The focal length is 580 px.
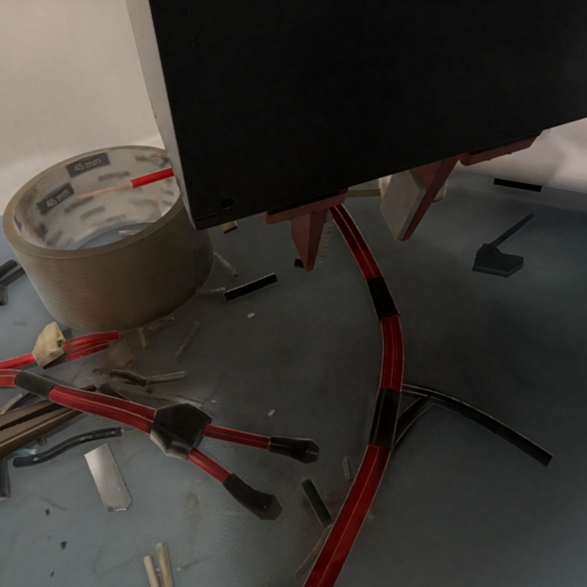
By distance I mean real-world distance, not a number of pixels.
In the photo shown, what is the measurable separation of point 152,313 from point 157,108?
129mm

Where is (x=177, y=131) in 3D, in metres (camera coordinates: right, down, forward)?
(-0.024, -0.033, 0.119)

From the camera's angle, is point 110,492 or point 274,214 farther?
point 110,492

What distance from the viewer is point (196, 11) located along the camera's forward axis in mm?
95

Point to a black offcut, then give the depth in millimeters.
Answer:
(271,280), 272 millimeters

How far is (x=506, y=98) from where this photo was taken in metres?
0.15

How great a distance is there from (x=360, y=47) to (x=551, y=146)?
197 millimetres

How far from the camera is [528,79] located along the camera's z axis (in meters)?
0.15

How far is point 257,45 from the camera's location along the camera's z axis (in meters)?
0.11

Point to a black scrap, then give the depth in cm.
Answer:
(506, 264), 26.4 cm

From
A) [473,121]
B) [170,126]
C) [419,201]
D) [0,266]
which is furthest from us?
[0,266]

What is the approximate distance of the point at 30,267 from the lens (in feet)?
0.80

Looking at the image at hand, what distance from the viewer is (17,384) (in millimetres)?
226

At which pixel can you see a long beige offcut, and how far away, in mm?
[163, 560], 184 mm

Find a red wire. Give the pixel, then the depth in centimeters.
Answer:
[376,457], 19.9 centimeters

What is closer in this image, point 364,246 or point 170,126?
point 170,126

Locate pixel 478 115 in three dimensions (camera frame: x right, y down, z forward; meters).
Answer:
(0.050, -0.048, 0.157)

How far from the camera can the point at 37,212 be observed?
10.97 inches

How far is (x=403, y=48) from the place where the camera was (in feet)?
0.40

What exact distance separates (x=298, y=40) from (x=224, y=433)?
0.456ft

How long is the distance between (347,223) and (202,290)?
2.93 inches
